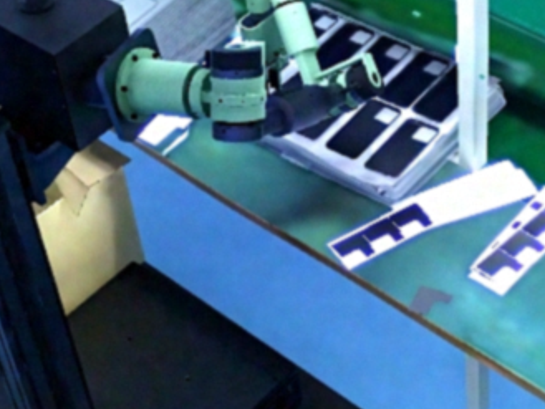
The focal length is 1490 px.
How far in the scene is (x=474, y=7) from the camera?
2.75m

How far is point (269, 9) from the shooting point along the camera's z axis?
9.591ft

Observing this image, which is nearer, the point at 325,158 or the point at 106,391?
the point at 325,158

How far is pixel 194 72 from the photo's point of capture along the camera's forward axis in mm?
2490

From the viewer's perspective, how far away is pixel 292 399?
336.8cm

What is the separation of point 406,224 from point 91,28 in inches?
31.07

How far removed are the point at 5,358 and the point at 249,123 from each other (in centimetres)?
82.5

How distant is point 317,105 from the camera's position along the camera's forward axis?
2.63 meters

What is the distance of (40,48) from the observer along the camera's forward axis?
251.3 cm

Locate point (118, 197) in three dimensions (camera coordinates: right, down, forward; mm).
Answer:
(-356, -15, 3457)

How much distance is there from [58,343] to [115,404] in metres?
0.38

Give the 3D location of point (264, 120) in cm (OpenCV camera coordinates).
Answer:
(-1.4, -14.2, 251.4)

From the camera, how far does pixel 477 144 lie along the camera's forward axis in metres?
3.00

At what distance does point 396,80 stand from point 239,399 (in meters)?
0.77

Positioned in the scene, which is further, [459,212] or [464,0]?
[459,212]

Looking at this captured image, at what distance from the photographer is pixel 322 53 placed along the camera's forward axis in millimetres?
3297

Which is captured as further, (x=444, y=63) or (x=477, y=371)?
(x=477, y=371)
